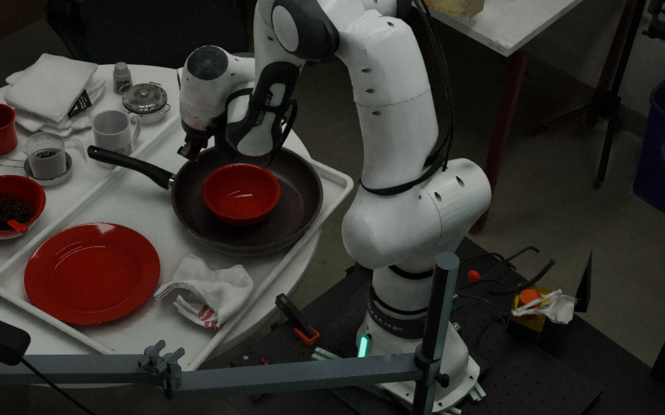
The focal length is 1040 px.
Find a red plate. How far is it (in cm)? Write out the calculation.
Pixel: (118, 272)
Edge pixels: (24, 287), (159, 260)
Size in the image = sqrt((159 - 24)^2 + (287 - 260)^2) = 138 px
True size ≈ 25.8 cm
Distance = focal length * true size / size in the image = 1040 * 25.8 / 138 = 194.4 cm
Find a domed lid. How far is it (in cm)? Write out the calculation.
Pixel: (137, 99)
Edge pixels: (122, 97), (166, 97)
Size in the image = 166 - 122 = 44 px
True size ≈ 9.6 cm
Distance = focal length * true size / size in the image = 1040 * 9.6 / 44 = 226.9 cm
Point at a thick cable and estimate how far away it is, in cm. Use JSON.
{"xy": [541, 273], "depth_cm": 189.8}
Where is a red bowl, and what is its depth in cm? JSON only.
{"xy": [239, 187], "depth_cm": 220.3}
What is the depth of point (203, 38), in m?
2.94
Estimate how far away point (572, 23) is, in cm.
346.6
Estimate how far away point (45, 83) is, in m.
2.32
